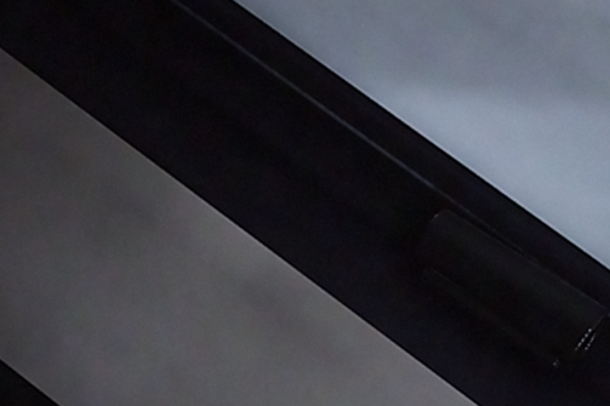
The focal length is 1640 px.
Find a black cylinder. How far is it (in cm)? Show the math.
Pixel: (540, 326)
Opposite edges: (419, 238), (590, 345)
Size in pixels = sqrt((590 - 419)^2 + (345 - 238)^2) = 202 px
Actual size ≈ 3.9 cm
Distance from the camera = focal length * actual size / size in pixels = 1640 * 3.9 / 202 = 31.7 cm
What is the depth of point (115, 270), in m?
1.046
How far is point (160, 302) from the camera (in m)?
1.040
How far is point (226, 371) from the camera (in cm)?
102.3
